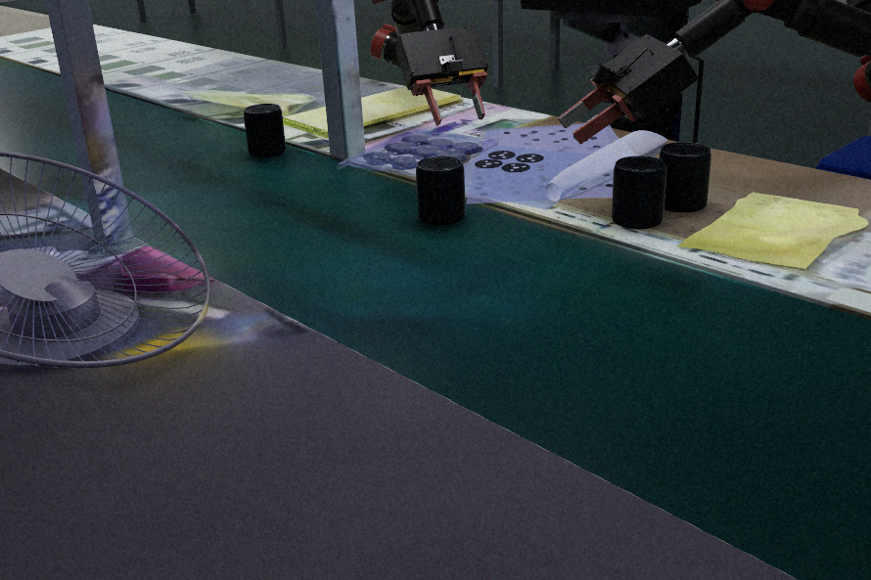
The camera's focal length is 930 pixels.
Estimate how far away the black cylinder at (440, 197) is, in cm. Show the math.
Physical size ≈ 10.4 cm
Edges: (440, 156), (440, 225)
Size in pixels = 225 - 156 = 69 px
Depth = focal length · physical size / size in pixels = 930 · 10.4 / 69 = 140.2 cm
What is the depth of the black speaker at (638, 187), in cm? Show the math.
Physical size ≈ 10.5 cm
Edges: (637, 228), (640, 155)
Size in pixels = √((640 - 637)² + (228 - 155)²) = 73 px
Depth = focal length · physical size / size in pixels = 930 · 10.5 / 73 = 133.8 cm
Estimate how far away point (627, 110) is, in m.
1.247
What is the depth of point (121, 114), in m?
2.062
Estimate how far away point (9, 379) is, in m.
1.022
